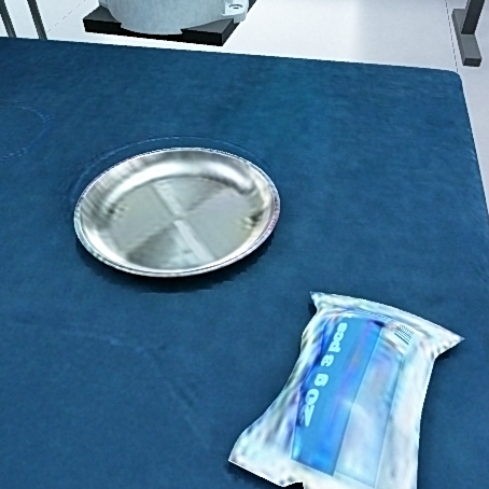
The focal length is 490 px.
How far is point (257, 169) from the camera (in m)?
0.37
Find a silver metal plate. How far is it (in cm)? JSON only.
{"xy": [138, 225], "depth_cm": 34.5}
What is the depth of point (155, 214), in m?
0.35
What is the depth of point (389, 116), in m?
0.44
